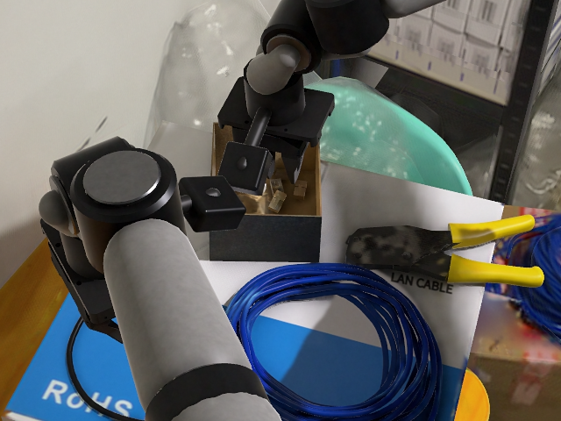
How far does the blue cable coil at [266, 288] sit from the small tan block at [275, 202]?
124 millimetres
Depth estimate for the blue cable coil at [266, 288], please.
1125 millimetres
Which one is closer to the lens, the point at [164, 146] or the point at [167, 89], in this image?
The point at [164, 146]
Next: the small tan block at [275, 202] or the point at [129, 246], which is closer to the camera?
The point at [129, 246]
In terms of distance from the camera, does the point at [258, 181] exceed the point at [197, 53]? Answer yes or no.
No
